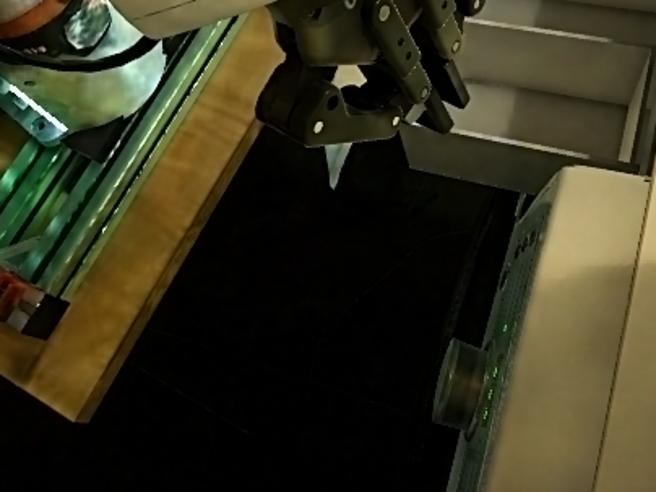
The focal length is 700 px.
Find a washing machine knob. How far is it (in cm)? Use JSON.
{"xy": [455, 410], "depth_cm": 39.6}
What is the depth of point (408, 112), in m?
0.297
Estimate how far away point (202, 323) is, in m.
1.460
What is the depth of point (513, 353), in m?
0.352
